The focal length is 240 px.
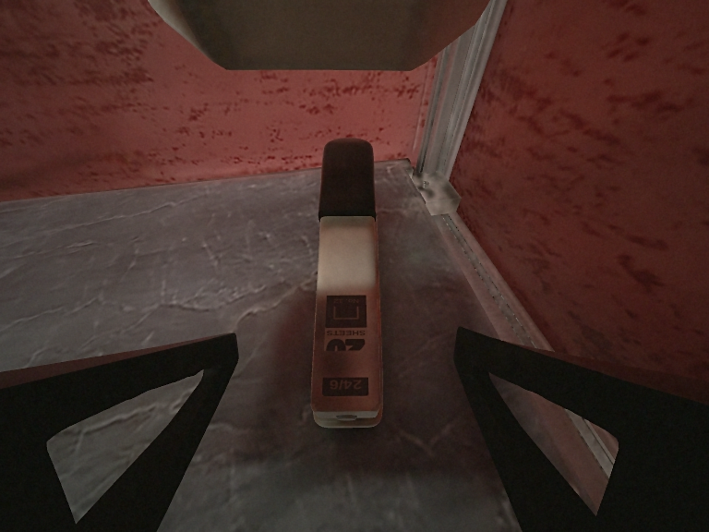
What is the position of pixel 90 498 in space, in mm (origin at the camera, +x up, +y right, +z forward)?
(-85, -97, 88)

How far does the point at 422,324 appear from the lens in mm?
129

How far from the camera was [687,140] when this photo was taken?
9.5 centimetres

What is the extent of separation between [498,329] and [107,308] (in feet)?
0.825

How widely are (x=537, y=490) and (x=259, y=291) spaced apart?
0.454ft

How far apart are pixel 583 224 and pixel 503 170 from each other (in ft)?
0.255

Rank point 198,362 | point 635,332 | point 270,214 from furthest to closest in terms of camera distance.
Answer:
point 270,214
point 635,332
point 198,362

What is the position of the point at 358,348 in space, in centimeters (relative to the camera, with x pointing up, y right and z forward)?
(-2.9, 0.1, 8.5)

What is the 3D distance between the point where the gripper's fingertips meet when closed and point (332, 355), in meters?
0.016

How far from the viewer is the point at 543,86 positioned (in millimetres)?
150

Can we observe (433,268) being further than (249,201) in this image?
No

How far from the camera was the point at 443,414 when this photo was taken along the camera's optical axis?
10.3 cm

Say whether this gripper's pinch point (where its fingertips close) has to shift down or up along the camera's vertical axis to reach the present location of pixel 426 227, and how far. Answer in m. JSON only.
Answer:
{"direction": "up", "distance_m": 0.063}

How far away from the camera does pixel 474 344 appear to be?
85mm

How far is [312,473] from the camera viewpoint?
0.092 metres

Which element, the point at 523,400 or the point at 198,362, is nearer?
the point at 198,362

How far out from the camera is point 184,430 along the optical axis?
0.239ft

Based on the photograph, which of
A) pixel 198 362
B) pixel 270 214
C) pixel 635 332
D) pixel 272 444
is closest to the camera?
pixel 198 362

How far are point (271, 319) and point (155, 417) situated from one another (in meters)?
0.061

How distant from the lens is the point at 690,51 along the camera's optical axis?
0.298 feet

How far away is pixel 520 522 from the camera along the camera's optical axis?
0.203 feet

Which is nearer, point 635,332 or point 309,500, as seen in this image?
point 309,500

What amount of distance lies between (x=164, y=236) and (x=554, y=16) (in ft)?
0.928

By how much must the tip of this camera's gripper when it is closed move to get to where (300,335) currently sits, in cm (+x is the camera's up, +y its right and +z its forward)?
(-0.2, -2.5, 2.6)

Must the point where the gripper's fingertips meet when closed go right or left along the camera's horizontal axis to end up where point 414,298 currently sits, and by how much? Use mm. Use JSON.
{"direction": "right", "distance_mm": 38}

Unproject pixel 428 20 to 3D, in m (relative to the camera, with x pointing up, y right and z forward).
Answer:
(0.019, 0.006, 0.018)

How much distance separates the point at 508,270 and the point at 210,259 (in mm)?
232
